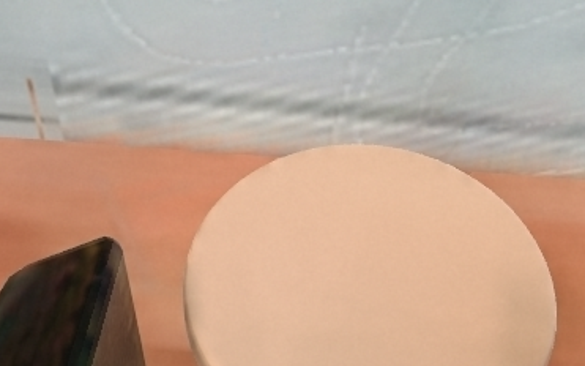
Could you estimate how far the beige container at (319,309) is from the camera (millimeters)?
The camera is 101 mm from the beige container at (319,309).

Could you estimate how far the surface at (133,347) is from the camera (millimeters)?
The camera is 95 mm from the surface at (133,347).

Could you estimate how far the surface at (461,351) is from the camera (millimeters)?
The camera is 98 mm from the surface at (461,351).

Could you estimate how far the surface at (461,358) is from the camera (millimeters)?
The camera is 98 mm from the surface at (461,358).

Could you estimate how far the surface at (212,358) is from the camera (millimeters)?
The camera is 96 mm from the surface at (212,358).

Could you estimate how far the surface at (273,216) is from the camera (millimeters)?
The camera is 108 mm from the surface at (273,216).

